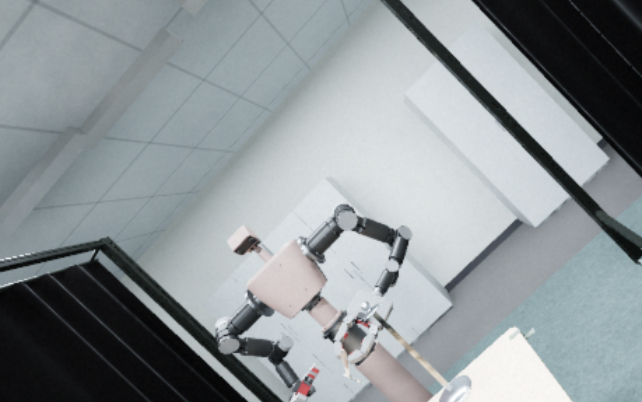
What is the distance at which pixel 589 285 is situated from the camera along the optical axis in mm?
2013

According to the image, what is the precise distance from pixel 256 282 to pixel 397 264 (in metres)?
0.636

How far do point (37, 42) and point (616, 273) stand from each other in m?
3.045

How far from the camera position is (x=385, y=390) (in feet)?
5.334

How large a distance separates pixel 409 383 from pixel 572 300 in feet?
4.087

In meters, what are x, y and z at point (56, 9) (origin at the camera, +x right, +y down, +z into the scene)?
(-0.994, -0.740, 1.683)

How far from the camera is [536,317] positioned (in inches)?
87.27

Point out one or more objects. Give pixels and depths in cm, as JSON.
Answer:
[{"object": "utensil stand", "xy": [451, 397], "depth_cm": 112.5}]

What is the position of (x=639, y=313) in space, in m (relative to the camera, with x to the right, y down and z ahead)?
(1.578, 0.556, 1.553)

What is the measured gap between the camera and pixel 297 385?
1.561m

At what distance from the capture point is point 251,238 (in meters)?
1.695

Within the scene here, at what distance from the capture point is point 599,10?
4.122ft

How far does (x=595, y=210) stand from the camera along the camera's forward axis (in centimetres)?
181.1

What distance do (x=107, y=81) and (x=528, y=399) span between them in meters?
2.353

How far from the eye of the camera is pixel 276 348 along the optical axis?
1.835m
